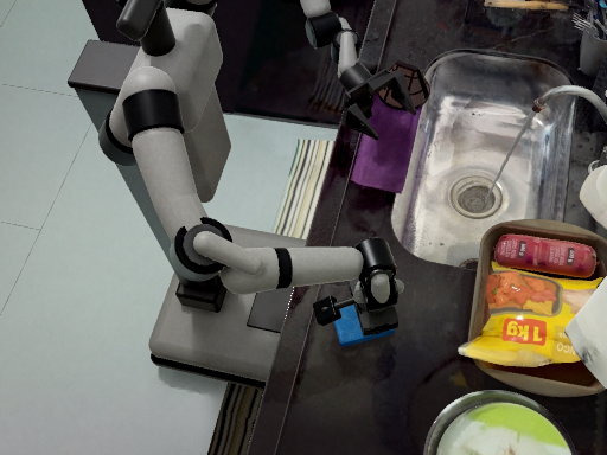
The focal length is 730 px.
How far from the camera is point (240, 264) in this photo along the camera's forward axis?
1.072 meters

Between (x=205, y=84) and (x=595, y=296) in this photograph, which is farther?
(x=205, y=84)

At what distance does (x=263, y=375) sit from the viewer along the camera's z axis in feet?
6.985

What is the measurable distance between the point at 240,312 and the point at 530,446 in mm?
1151

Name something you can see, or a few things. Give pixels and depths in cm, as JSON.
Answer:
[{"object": "wooden utensils", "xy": [541, 5], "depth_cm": 167.5}, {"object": "metal tap", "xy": [587, 95], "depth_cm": 133.1}, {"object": "red meat roll pack", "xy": [530, 257], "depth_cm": 139.3}]

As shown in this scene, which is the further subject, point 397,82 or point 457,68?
point 457,68

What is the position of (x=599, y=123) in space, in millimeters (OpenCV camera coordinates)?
(635, -223, 1562)

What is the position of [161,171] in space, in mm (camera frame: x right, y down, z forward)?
(-212, -84, 1088)

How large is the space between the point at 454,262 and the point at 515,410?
1.555 ft

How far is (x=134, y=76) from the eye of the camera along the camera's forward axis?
43.96 inches

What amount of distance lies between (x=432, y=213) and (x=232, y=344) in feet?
2.554

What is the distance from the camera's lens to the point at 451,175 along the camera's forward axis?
1.770 m

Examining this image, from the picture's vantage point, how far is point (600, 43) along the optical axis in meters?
1.555

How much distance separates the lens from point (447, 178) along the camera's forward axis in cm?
176.7

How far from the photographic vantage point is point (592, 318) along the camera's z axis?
110.6 centimetres

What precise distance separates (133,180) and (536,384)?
950 mm

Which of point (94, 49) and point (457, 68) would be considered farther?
point (457, 68)

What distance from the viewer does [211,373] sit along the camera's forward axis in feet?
7.303
